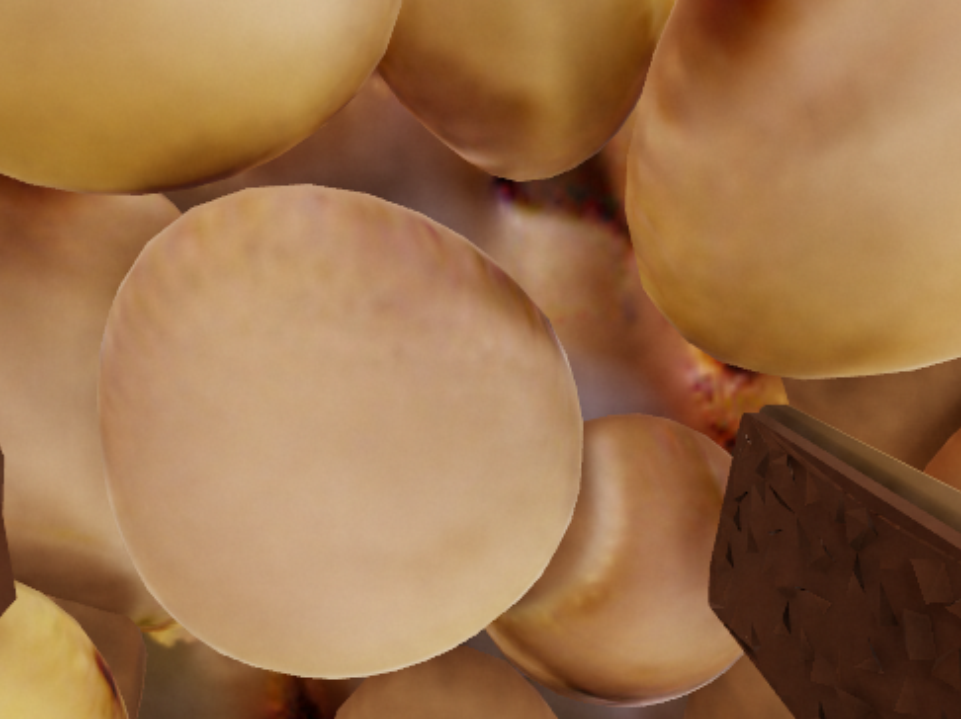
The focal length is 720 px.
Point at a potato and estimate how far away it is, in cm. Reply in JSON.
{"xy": [317, 502], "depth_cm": 7.5}
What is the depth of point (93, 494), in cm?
12.2
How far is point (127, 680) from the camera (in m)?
0.146
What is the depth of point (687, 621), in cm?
12.1
